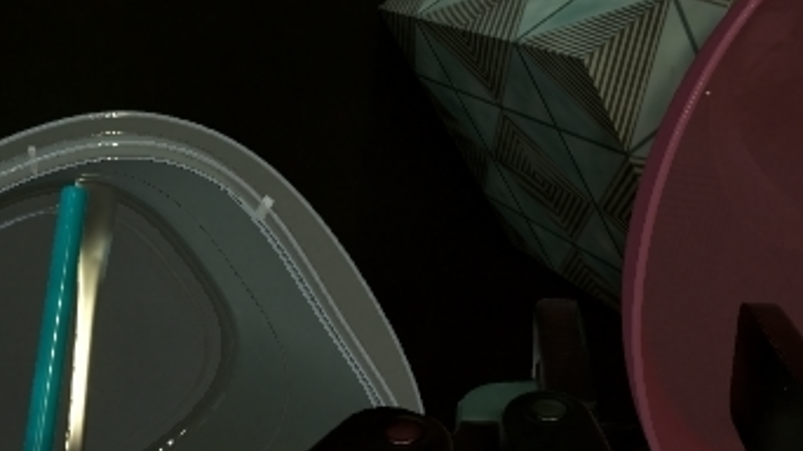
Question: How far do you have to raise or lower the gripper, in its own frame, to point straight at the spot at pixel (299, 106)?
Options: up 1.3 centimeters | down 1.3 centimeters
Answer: up 1.3 centimeters

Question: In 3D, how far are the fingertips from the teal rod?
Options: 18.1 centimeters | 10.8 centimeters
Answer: 18.1 centimeters

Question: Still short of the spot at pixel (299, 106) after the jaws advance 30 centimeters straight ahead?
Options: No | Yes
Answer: No

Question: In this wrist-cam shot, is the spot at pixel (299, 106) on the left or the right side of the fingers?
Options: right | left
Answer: left

